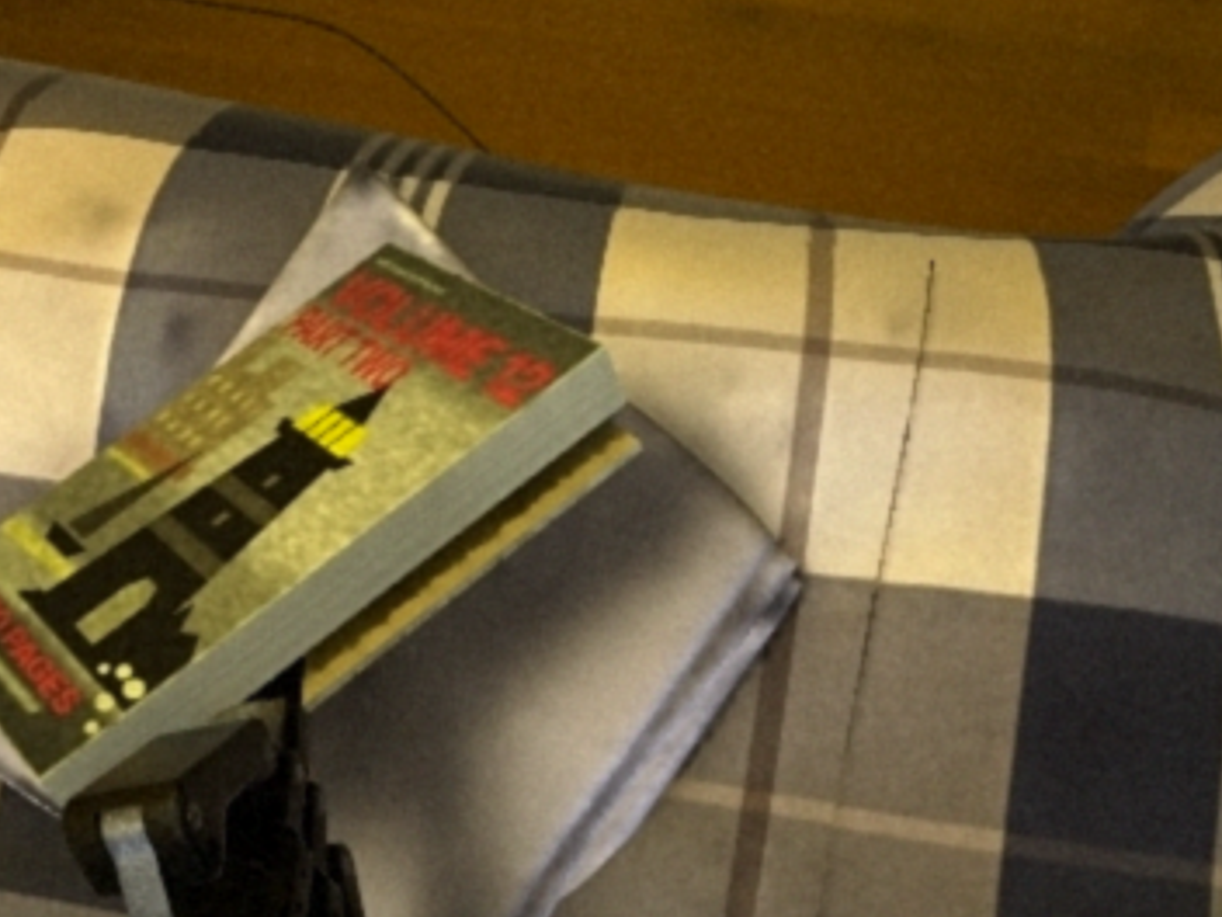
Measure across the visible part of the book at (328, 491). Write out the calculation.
Physical span ≈ 17.1 cm
Edge pixels: (0, 731), (558, 323)
Span in pixels = √((558 - 0)² + (731 - 323)²) = 691 px
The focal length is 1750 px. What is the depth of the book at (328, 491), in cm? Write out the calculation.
Depth = focal length × physical span / span in pixels = 1750 × 17.1 / 691 = 43.3 cm
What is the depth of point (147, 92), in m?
0.699
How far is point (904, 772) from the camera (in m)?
0.544
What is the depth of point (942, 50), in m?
1.413
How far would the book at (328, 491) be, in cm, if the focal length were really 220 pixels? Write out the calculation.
Depth = focal length × physical span / span in pixels = 220 × 17.1 / 691 = 5.4 cm
